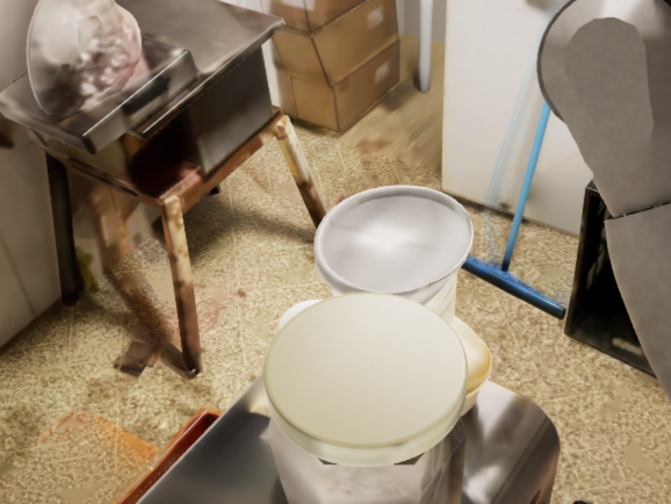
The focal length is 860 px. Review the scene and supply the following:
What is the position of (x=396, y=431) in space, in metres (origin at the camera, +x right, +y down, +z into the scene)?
(0.034, 0.100, 0.480)

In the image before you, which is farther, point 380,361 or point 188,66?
point 188,66

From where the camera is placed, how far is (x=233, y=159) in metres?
2.211

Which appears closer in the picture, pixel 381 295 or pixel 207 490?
pixel 381 295

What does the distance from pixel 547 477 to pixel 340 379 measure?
1.050 ft

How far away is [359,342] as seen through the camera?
20.92 inches

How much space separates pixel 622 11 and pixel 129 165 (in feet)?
5.172

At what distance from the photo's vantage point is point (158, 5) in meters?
2.194

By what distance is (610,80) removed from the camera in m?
0.632

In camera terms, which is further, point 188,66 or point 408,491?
point 188,66

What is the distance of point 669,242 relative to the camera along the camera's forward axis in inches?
24.90

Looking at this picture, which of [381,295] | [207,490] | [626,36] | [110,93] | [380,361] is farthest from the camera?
[110,93]

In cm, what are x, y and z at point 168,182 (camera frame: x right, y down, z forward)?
(-40.5, -16.8, 206.6)

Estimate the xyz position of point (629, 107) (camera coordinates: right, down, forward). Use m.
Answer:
(0.212, -0.105, 0.627)

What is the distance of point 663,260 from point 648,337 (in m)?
0.065

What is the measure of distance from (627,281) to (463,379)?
0.734ft

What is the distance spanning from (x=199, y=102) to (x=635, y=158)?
151.3 cm

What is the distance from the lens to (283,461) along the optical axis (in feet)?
1.761

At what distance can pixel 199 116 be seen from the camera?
203.1 cm

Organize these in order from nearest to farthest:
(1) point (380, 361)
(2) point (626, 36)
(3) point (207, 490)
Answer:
1. (1) point (380, 361)
2. (2) point (626, 36)
3. (3) point (207, 490)

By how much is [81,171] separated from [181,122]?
0.350 metres

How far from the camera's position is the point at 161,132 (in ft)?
6.860

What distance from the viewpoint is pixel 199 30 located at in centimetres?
208.2
